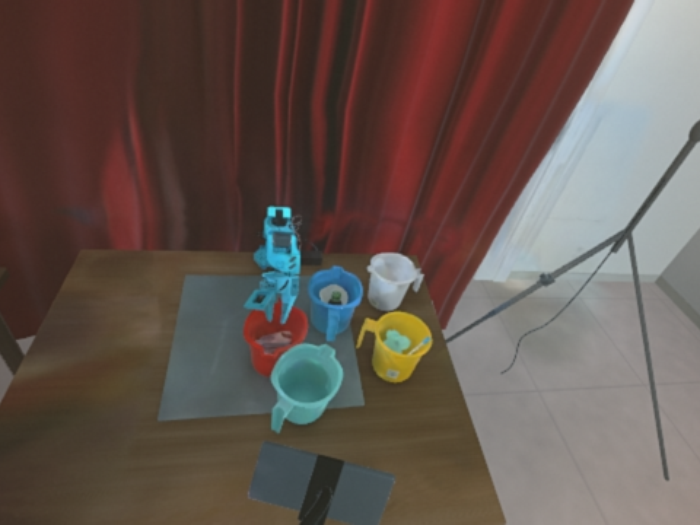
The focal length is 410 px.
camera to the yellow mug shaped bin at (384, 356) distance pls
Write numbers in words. eighty-seven centimetres
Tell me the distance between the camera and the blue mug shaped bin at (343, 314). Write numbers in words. ninety-four centimetres
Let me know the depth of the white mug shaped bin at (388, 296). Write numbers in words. one hundred four centimetres
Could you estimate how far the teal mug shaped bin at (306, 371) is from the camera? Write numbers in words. eighty-six centimetres
